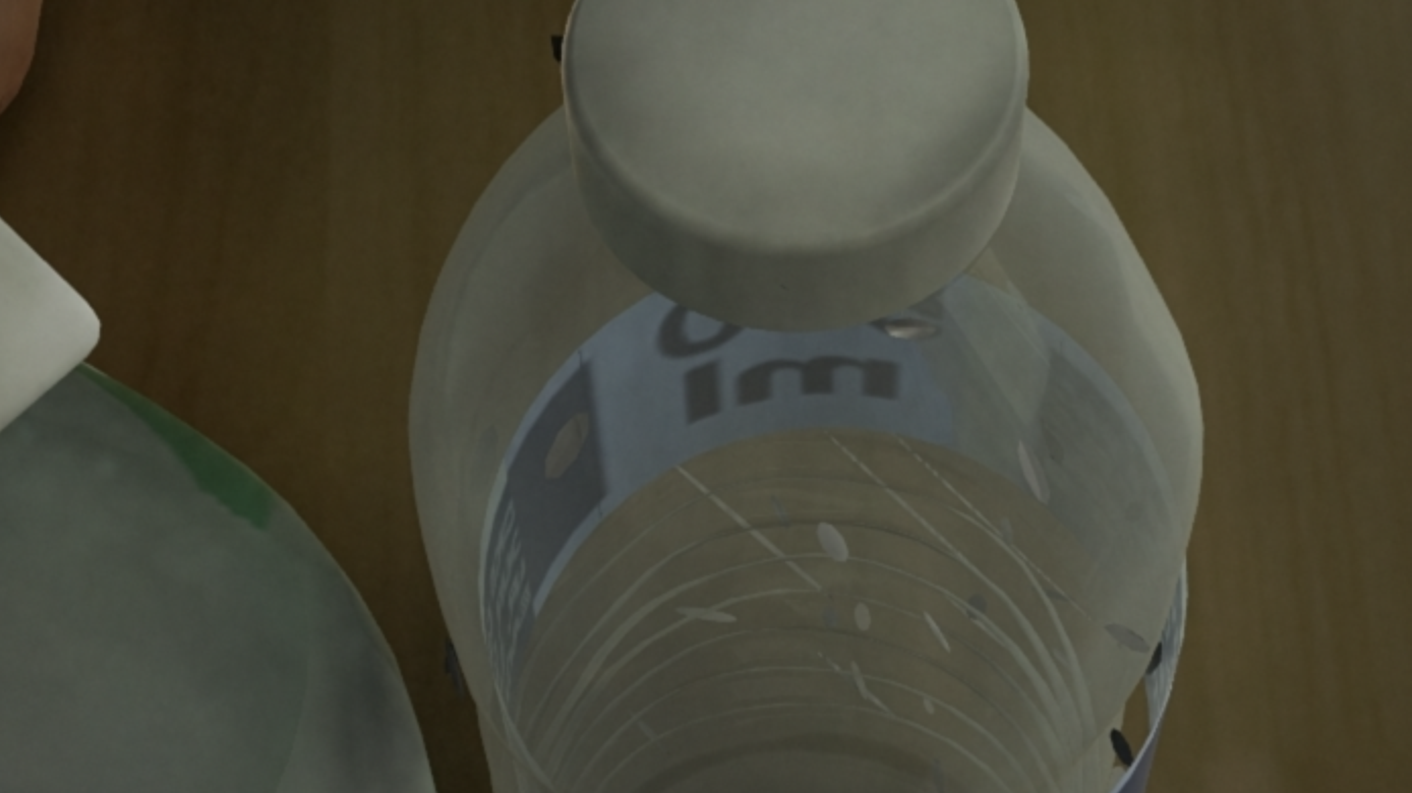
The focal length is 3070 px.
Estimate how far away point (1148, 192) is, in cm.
43.4
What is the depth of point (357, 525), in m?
0.403
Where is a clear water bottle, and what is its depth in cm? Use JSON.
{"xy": [737, 460], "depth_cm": 21.3}
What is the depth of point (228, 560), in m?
0.271
